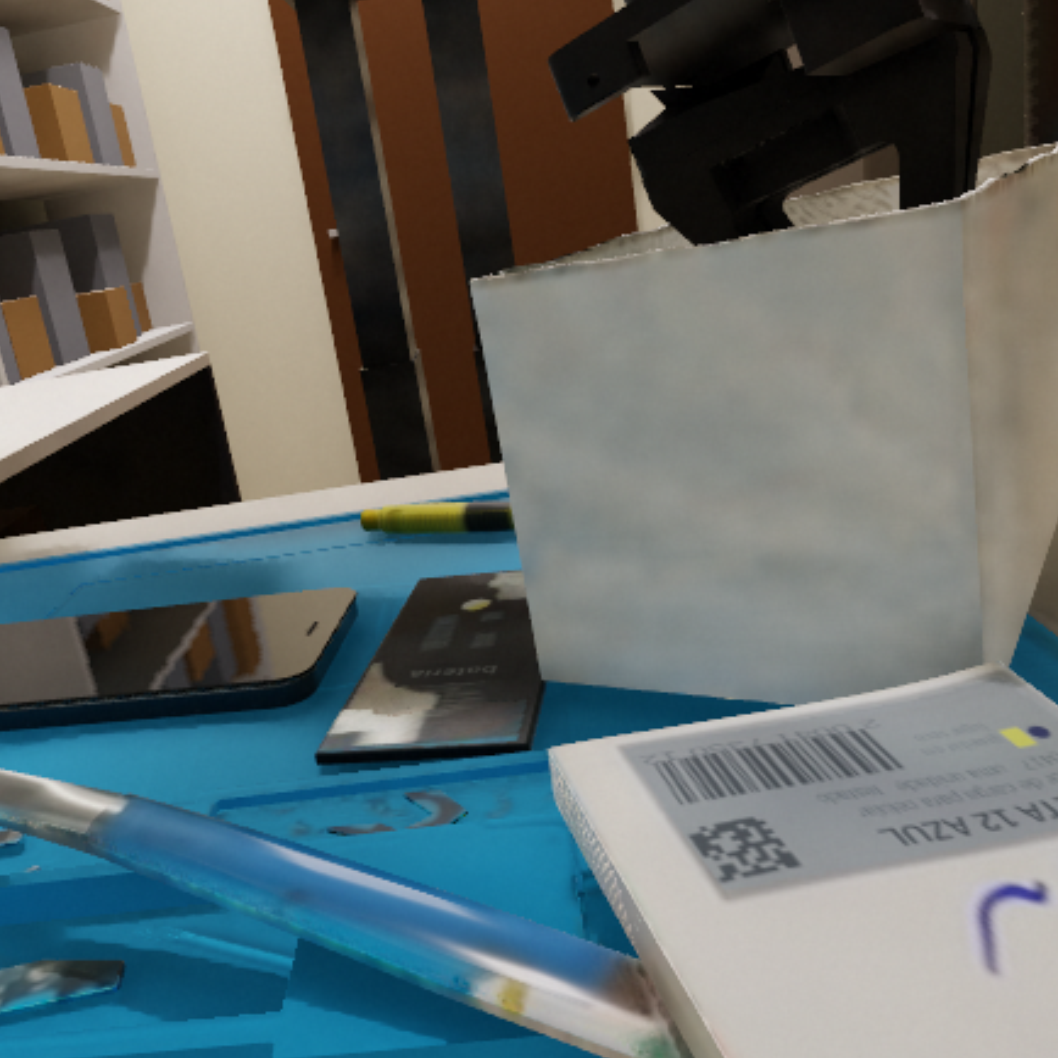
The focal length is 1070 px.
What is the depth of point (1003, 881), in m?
0.129
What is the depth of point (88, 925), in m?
0.191
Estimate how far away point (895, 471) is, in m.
0.187
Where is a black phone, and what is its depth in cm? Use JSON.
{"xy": [196, 708], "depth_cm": 26.8}
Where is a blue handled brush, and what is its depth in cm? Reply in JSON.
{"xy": [588, 1015], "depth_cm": 12.9}
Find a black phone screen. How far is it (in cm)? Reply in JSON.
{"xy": [198, 639], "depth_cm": 30.1}
